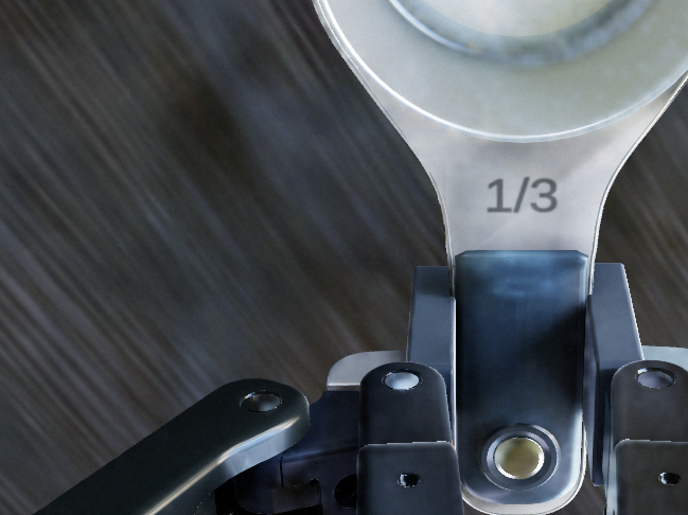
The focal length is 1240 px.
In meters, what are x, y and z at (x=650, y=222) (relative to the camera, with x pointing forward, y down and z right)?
(0.287, -0.008, 0.072)

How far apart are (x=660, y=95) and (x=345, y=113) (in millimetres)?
112

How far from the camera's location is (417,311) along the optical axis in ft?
0.64

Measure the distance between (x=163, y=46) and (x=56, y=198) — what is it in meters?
0.05

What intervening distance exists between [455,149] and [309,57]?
3.84 inches

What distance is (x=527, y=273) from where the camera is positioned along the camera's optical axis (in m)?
0.19

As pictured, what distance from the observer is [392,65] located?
0.632 ft

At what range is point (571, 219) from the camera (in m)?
0.19

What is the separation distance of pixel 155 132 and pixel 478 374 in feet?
0.39

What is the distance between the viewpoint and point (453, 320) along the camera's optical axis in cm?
19.1

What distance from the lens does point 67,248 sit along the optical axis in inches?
11.94

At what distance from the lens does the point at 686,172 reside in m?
0.28

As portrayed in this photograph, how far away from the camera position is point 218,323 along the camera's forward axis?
1.011 ft

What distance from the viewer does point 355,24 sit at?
19.0 cm

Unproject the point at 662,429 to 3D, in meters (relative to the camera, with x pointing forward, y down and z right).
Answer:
(0.155, 0.022, 0.041)

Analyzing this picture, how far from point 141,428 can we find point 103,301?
0.120ft

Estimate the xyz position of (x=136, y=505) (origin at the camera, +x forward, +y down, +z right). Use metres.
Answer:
(0.147, 0.029, -0.024)
